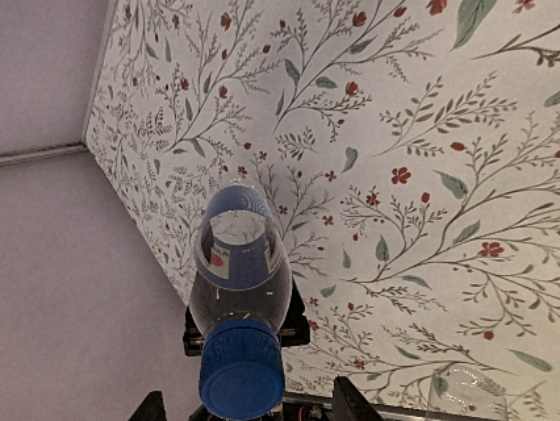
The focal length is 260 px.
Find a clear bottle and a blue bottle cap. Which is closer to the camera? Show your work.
Clear bottle: at (230, 271), depth: about 11.6 cm
Blue bottle cap: at (256, 386), depth: about 8.6 cm
Compare the depths: 8.6 < 11.6
Closer to the camera: blue bottle cap
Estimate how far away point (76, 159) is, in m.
0.67
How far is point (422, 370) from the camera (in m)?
0.31
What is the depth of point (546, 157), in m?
0.19
